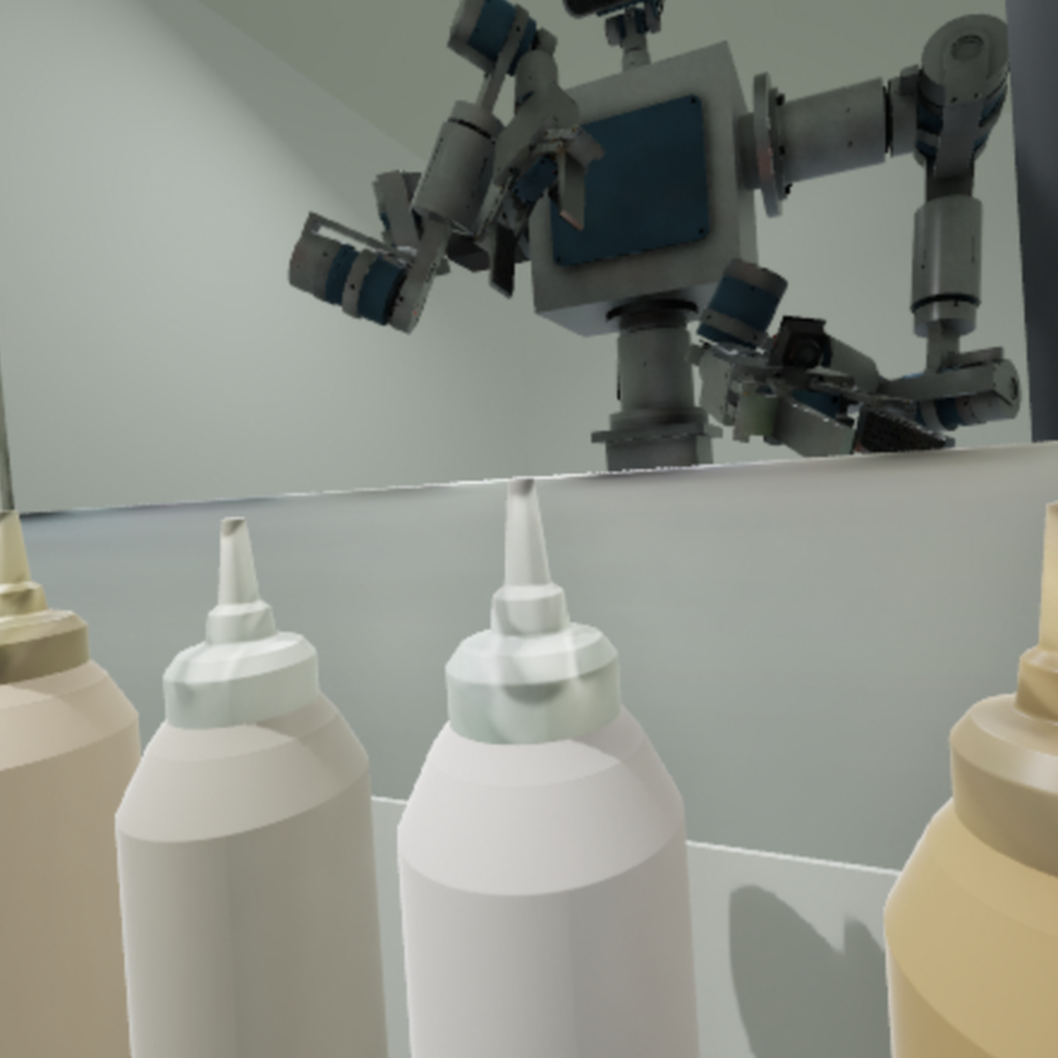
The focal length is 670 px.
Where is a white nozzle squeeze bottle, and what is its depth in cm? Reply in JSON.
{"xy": [252, 903], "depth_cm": 14.2}
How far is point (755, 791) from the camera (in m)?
0.16
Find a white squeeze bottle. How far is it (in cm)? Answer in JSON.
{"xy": [527, 831], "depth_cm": 10.9}
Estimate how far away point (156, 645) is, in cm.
23.3
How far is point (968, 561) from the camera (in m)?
0.14
